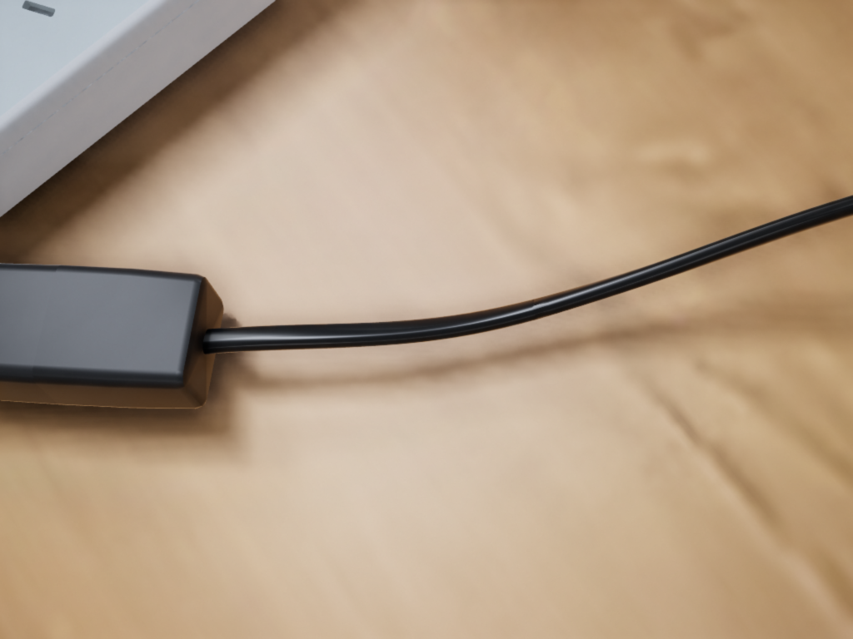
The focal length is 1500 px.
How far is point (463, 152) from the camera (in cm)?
31.8
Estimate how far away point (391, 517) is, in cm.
29.8
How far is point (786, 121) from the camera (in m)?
0.310
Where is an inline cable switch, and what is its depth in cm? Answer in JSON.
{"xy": [96, 334], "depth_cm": 29.7}
